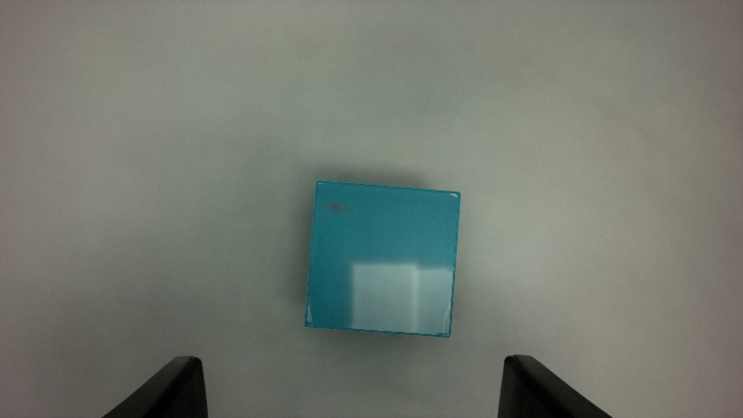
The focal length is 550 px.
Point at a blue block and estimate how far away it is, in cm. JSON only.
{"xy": [391, 254], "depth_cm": 14.7}
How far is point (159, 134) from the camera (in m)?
0.185
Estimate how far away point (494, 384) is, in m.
0.187
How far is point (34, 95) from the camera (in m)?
0.183
